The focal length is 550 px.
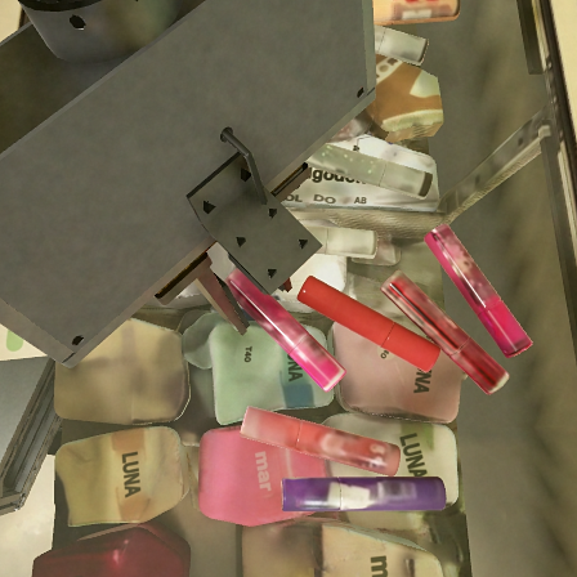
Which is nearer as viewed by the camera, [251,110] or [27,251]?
[27,251]

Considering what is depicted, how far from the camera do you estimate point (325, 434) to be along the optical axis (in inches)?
11.56

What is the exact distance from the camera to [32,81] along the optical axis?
5.61 inches

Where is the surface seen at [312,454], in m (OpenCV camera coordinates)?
(0.013, 0.088, 0.294)

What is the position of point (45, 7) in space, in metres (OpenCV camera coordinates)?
(-0.059, -0.069, 0.131)

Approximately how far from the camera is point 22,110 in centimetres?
13.8

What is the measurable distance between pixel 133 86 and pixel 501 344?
0.254 meters

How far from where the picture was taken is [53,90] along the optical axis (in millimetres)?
139

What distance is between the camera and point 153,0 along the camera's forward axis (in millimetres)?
136

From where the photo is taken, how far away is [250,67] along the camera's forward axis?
17.0 cm

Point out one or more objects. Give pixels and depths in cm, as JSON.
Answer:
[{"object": "orange red lip gloss", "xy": [372, 321], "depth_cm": 31.0}, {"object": "peach lip balm", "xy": [407, 13], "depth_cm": 36.9}, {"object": "coral gloss tube", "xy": [343, 443], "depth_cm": 29.3}, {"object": "translucent cosmetic tube", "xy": [362, 161], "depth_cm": 33.5}, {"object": "pink lip gloss tube", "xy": [447, 240], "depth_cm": 32.6}]

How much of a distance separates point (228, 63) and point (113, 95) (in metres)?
0.039

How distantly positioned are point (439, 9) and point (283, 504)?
1.085 feet

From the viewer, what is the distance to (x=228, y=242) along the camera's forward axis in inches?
7.73

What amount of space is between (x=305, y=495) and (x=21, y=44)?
0.236 metres

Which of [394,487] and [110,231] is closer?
[110,231]

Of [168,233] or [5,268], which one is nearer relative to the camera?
[5,268]

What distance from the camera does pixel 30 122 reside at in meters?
0.134
